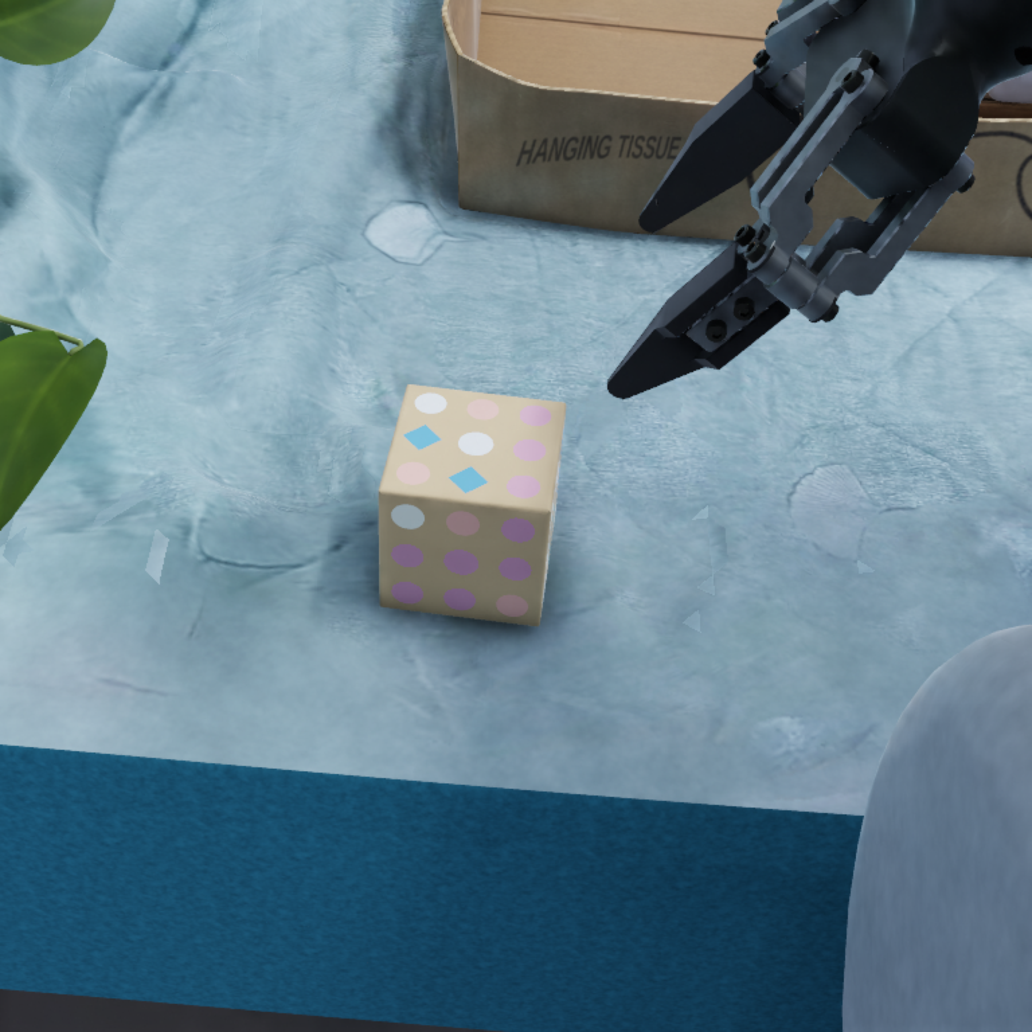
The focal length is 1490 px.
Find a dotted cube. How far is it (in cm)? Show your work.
Pixel: (480, 458)
Edge pixels: (453, 616), (480, 392)
Size in pixels = √((480 - 453)² + (616 - 392)²) = 226 px
Actual size ≈ 7.8 cm
Depth = focal length × actual size / size in pixels = 1490 × 7.8 / 226 = 51.4 cm
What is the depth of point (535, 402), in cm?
51.4
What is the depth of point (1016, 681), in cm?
23.0
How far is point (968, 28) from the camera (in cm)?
35.6
